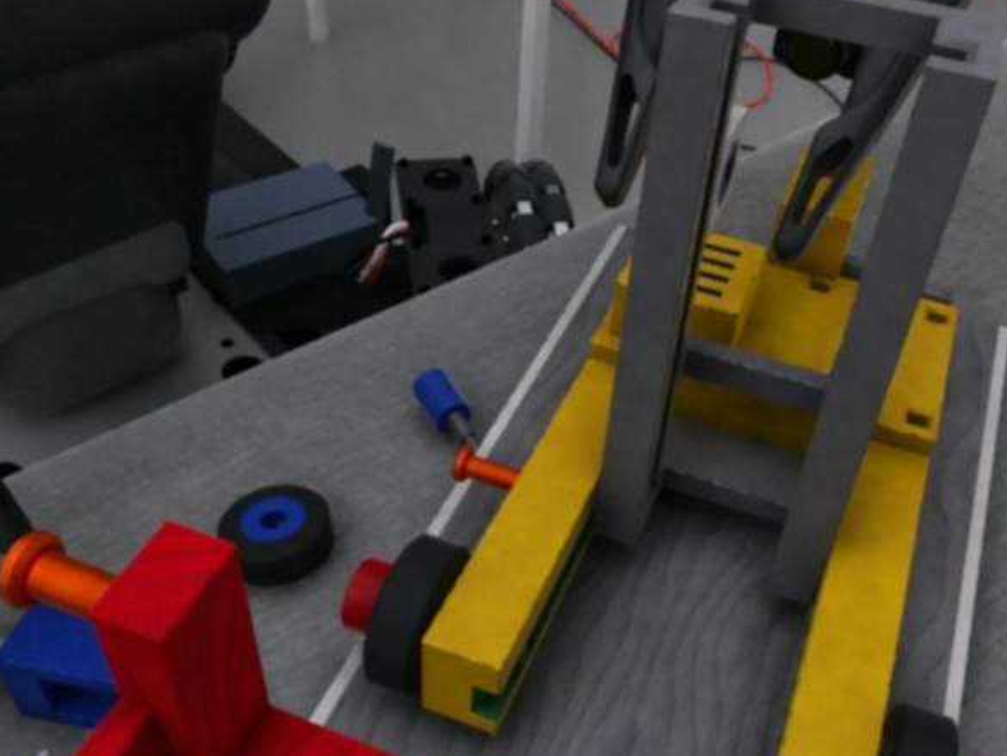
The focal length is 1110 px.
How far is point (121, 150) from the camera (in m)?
0.488
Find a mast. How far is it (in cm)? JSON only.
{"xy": [711, 469], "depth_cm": 24.5}
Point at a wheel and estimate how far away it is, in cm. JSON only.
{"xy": [265, 522], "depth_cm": 26.1}
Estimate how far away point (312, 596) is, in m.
0.251
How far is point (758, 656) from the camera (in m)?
0.227
